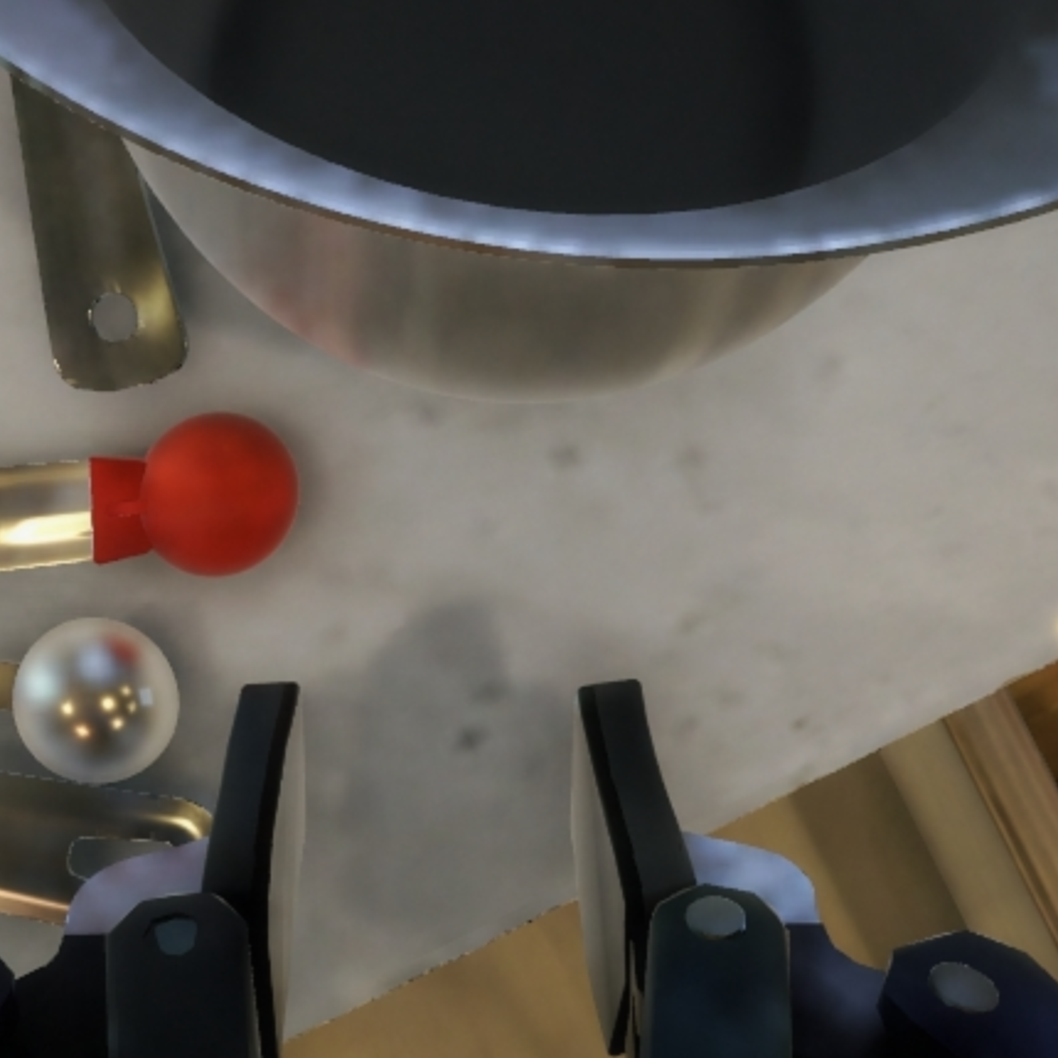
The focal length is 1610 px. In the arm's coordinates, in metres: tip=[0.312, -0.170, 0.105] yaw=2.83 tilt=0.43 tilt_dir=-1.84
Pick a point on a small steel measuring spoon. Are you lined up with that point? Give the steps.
Small steel measuring spoon: at (97, 727)
Going straight down, the gripper lands at: (440, 707)
Error right in the image ~ -0.043 m
Error up in the image ~ -0.001 m
Image right, in the arm's axes = (cos(yaw), sin(yaw)) = (cos(2.83), sin(2.83)) = (-0.952, 0.307)
Image up, in the arm's axes = (-sin(yaw), cos(yaw)) = (-0.307, -0.952)
Move = error right * image right + error up * image up = -0.043 * (-0.952, 0.307) + (-0.001) * (-0.307, -0.952) = (0.041, -0.012) m
Goal = tip + move = (0.312, -0.170) + (0.041, -0.012) = (0.353, -0.182) m
Length of the move = sqrt(0.041**2 + (-0.012)**2) = 0.043 m
Lined up (within 0.02 m)? 0.043 >= 0.02, so no
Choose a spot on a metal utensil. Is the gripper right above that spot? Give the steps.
Metal utensil: at (84, 232)
Going straight down, the gripper lands at: (440, 707)
Error right in the image ~ -0.046 m
Error up in the image ~ 0.063 m
Image right, in the arm's axes = (cos(yaw), sin(yaw)) = (cos(2.83), sin(2.83)) = (-0.952, 0.307)
Image up, in the arm's axes = (-sin(yaw), cos(yaw)) = (-0.307, -0.952)
Move = error right * image right + error up * image up = -0.046 * (-0.952, 0.307) + 0.063 * (-0.307, -0.952) = (0.024, -0.074) m
Goal = tip + move = (0.312, -0.170) + (0.024, -0.074) = (0.336, -0.244) m
Length of the move = sqrt(0.024**2 + (-0.074)**2) = 0.078 m
Lined up (within 0.02 m)? 0.078 >= 0.02, so no
